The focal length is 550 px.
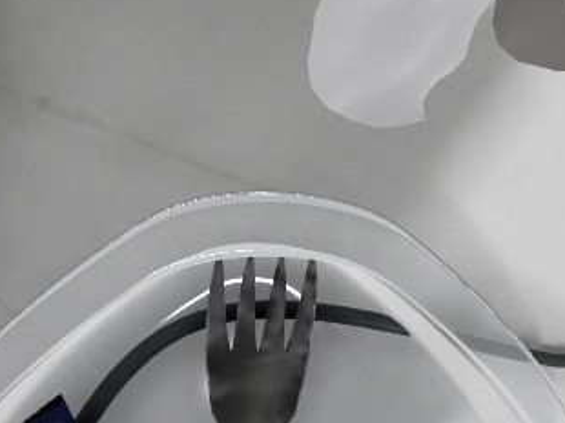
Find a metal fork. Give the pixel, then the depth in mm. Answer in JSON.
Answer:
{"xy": [261, 411], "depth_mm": 136}

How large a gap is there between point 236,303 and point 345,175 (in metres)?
0.041

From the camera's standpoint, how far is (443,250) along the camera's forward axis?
14.1cm

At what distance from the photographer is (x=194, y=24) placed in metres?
0.128

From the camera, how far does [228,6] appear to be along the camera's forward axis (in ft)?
0.421

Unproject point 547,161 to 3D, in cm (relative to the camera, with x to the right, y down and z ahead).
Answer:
(7.4, -1.5, 14.1)

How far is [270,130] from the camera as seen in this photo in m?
0.133

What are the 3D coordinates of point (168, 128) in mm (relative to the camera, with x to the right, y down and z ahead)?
(-28, -20, 131)

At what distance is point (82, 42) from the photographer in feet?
0.413

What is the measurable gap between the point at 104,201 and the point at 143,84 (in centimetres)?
3.0

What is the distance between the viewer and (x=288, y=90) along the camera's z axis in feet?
0.434

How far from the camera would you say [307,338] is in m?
0.125

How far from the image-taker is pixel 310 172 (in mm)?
135

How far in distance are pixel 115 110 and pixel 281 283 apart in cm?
5.9
